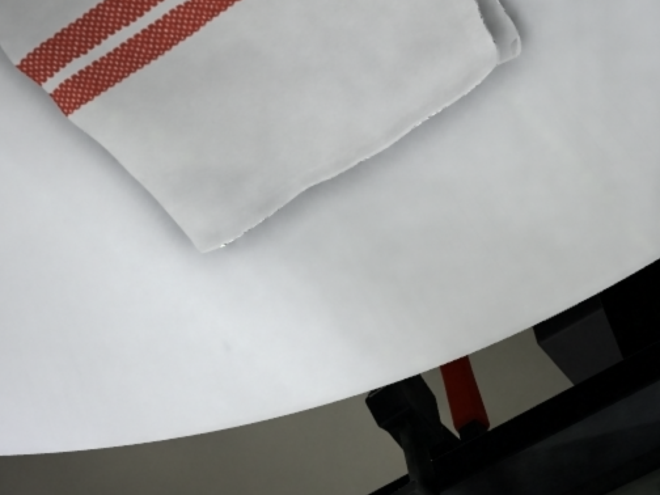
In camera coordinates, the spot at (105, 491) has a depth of 62 in.
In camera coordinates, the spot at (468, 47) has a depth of 12 in.
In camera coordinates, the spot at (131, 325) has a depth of 15 in.
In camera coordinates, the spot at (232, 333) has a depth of 16 in.
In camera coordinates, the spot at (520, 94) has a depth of 13 in.
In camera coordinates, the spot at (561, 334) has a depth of 46 in.
